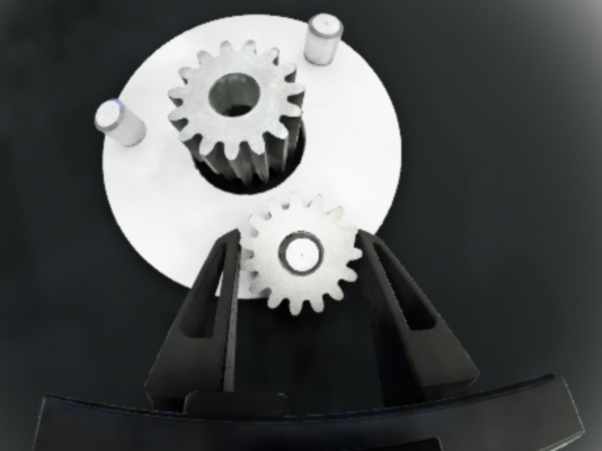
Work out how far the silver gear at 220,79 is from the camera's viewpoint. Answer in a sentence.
I'd say 3.6 in.
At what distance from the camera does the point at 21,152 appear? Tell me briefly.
Around 5.2 in.
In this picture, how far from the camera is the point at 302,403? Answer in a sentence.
That's 5.4 in.
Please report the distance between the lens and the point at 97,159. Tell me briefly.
5.3 in.
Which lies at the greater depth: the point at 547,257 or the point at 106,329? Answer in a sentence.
The more distant is the point at 547,257.
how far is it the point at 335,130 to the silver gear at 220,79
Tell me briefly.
approx 2.4 in
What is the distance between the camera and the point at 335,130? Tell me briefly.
Roughly 5.4 in from the viewpoint.
